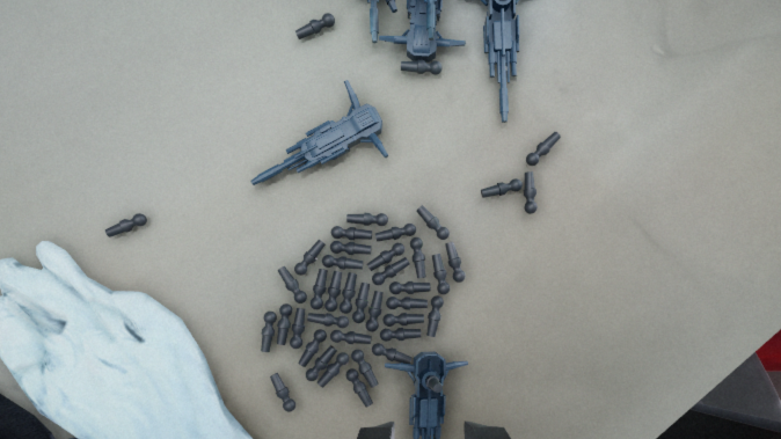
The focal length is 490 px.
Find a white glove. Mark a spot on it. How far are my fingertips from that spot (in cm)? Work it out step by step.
Where the fingertips would meet: pixel (429, 428), depth ≈ 22.7 cm
White glove: pixel (59, 339), depth ≈ 27.1 cm
Ahead = object depth - fingertip depth = 27.1 - 22.7 = 4.4 cm
Right of the fingertips ≈ -20.2 cm
Down from the fingertips ≈ -3.6 cm
Straight-line distance = √(ahead² + right² + down²) = √(4.4² + (-20.2)² + (-3.6)²) = 21.0 cm
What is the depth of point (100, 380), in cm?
27.0
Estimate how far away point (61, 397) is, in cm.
26.9
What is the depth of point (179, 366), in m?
0.27
